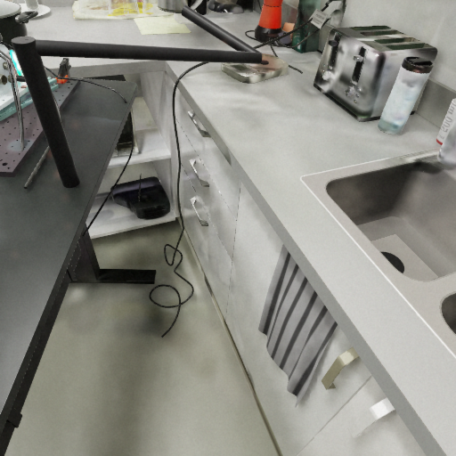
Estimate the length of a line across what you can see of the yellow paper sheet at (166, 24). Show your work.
Physical span ~ 21.4 cm
Edge pixels: (137, 26), (185, 24)
Span in the image = sqrt((185 - 137)**2 + (26 - 24)**2) = 48 px
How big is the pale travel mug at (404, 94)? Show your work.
Physical span ~ 16.3 cm
Edge pixels: (389, 134), (414, 72)
Span in the image = sqrt((414 - 389)**2 + (134 - 72)**2) = 67 px
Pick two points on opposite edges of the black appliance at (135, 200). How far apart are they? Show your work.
Physical span ~ 27.2 cm
Edge pixels: (118, 204), (166, 193)
Span in the image = sqrt((166 - 118)**2 + (204 - 193)**2) = 49 px
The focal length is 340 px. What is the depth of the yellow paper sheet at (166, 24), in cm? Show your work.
Distance = focal length * physical span / span in the image = 340 * 21.4 / 48 = 151.6 cm
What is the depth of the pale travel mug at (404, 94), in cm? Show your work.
Distance = focal length * physical span / span in the image = 340 * 16.3 / 67 = 82.7 cm
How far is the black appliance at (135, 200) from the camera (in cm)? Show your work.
Distance = focal length * physical span / span in the image = 340 * 27.2 / 49 = 188.7 cm
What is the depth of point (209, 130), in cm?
93.8
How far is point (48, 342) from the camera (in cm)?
139.5
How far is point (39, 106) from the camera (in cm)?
53.9
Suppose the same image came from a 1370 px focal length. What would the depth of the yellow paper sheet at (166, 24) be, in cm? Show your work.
Distance = focal length * physical span / span in the image = 1370 * 21.4 / 48 = 610.8 cm
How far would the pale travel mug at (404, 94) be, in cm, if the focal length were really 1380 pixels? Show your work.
Distance = focal length * physical span / span in the image = 1380 * 16.3 / 67 = 335.7 cm
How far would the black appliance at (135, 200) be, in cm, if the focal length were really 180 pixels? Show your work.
Distance = focal length * physical span / span in the image = 180 * 27.2 / 49 = 99.9 cm
